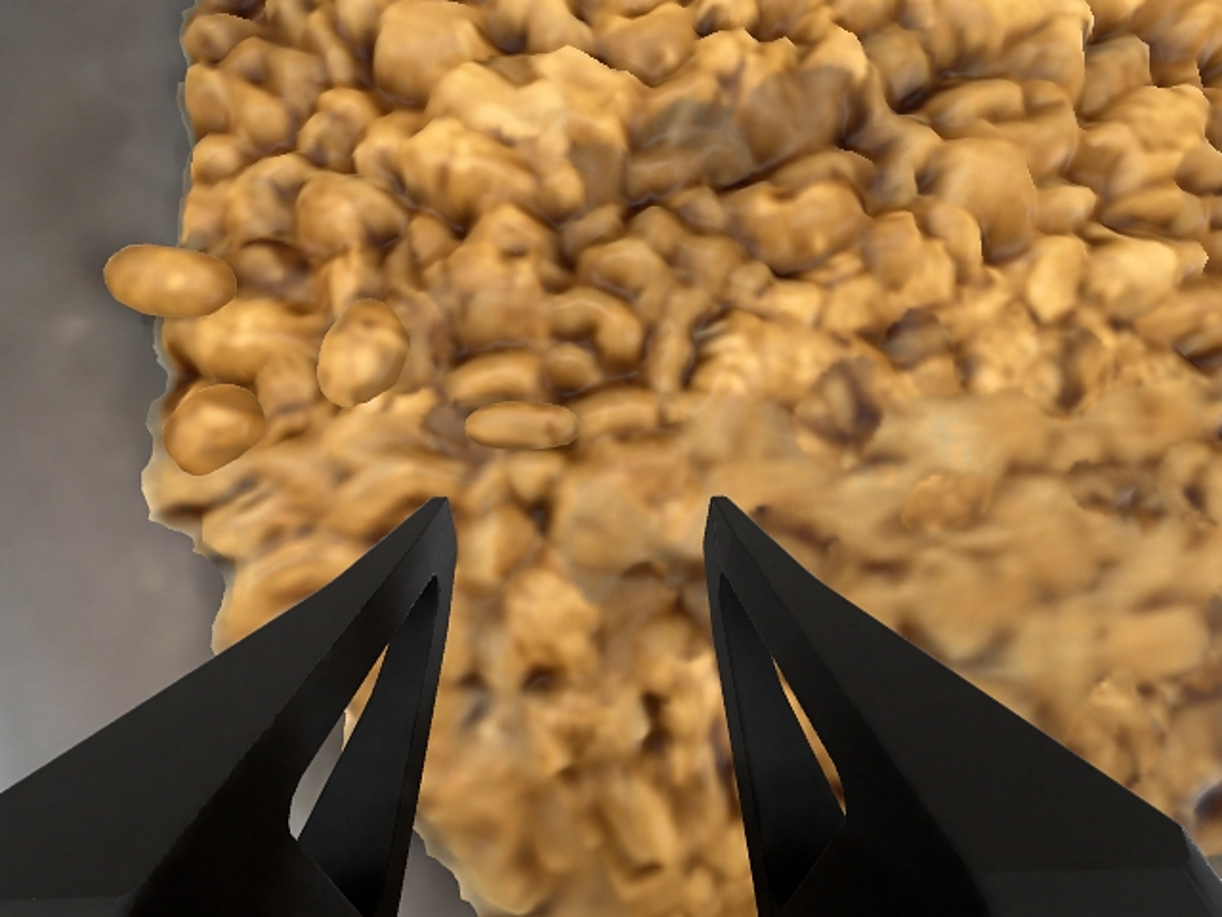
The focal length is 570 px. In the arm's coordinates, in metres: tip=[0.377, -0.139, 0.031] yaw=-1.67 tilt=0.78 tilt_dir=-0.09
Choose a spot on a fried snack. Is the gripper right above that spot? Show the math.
Fried snack: pixel (545, 417)
Where the gripper would land: (585, 519)
Gap right in the picture: about -0.012 m
Gap up in the picture: about 0.031 m
Picture right, in the arm's axes = (cos(yaw), sin(yaw)) = (cos(-1.67), sin(-1.67)) = (-0.099, -0.995)
Picture up, in the arm's axes = (-sin(yaw), cos(yaw)) = (0.995, -0.099)
Move = gap right * picture right + gap up * picture up = -0.012 * (-0.099, -0.995) + 0.031 * (0.995, -0.099) = (0.032, 0.009) m
Target = tip + move = (0.377, -0.139) + (0.032, 0.009) = (0.409, -0.130) m
Length of the move = sqrt(0.032^2 + 0.009^2) = 0.033 m
Lined up (within 0.02 m)? 0.033 >= 0.02, so no
